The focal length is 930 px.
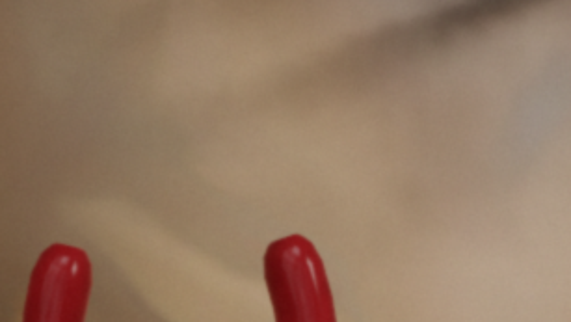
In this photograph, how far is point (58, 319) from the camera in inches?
4.36

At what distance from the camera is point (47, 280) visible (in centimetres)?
11.1

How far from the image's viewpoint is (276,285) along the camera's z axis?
0.376ft

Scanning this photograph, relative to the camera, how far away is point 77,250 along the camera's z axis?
11.4cm

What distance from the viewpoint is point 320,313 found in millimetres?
114

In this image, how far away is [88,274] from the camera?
0.114 metres

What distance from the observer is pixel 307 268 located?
11.4 centimetres

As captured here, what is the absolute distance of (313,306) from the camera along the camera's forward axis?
11.4 centimetres

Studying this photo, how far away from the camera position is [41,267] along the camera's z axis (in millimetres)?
112
